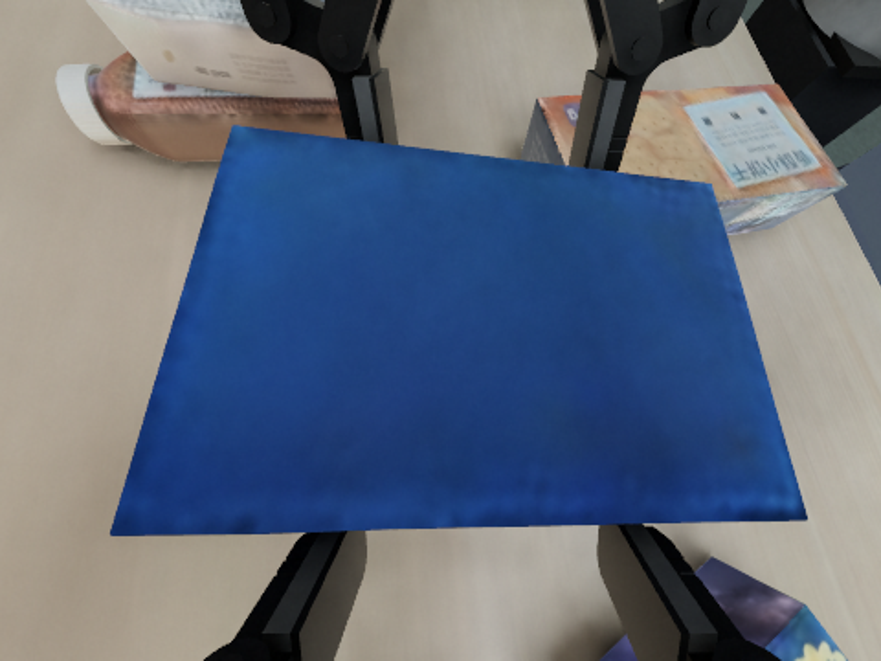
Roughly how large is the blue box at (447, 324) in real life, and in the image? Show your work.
Real span ≈ 15.5 cm
Edge pixels: (170, 331), (750, 318)
Span in pixels = √((750 - 170)² + (331 - 318)²) = 580 px
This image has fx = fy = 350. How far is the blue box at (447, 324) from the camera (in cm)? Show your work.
Depth = focal length · real span / span in pixels = 350 · 15.5 / 580 = 9.4 cm
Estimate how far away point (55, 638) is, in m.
0.157
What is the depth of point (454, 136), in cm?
27.6
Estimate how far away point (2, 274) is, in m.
0.200
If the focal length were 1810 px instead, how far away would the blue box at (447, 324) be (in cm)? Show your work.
Depth = focal length · real span / span in pixels = 1810 · 15.5 / 580 = 48.4 cm
